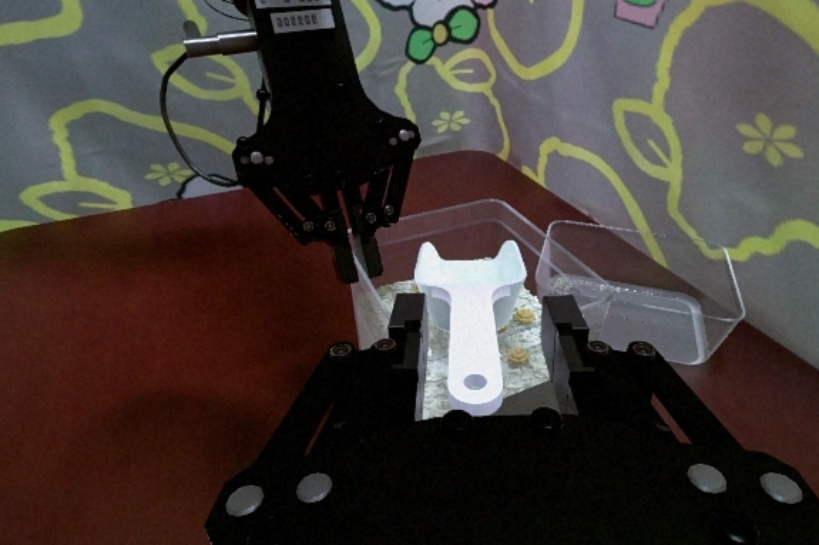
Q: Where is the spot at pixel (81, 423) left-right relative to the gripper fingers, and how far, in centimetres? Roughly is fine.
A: 24 centimetres to the left, roughly.
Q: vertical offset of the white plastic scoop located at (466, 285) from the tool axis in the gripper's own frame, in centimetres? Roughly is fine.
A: Move 3 centimetres down.
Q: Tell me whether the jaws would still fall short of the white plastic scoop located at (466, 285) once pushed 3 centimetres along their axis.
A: yes
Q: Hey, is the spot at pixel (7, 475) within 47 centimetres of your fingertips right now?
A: yes
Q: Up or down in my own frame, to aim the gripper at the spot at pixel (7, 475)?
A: Go down.
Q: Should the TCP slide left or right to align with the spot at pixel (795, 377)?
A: My answer: right.
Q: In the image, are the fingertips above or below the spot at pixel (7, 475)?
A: The fingertips appear above the spot at pixel (7, 475) in the image.
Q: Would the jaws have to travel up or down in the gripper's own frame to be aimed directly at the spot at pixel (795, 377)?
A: The gripper should go down.
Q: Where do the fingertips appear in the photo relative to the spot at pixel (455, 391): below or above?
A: The fingertips appear above the spot at pixel (455, 391) in the photo.
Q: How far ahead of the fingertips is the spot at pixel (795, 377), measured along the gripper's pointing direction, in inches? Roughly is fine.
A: About 6 inches, forward only.
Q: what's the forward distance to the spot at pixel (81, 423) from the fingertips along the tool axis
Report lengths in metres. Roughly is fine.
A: The spot at pixel (81, 423) is 0.11 metres ahead.
